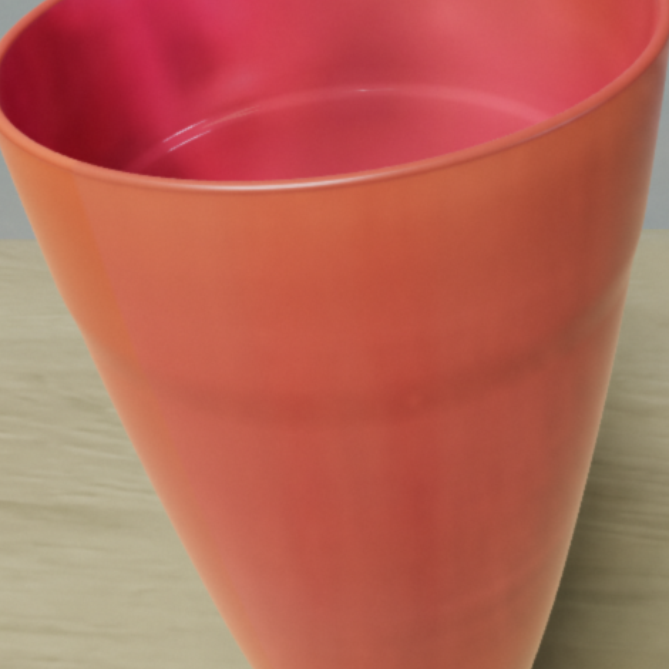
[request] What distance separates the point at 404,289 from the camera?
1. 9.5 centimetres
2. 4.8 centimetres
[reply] 1
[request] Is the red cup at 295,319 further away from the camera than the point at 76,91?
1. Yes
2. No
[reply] 2
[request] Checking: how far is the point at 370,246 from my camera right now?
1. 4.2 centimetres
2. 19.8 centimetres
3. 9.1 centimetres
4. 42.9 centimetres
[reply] 3
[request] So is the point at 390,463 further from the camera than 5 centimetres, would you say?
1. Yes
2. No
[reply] 1
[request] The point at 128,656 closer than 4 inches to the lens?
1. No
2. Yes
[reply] 1
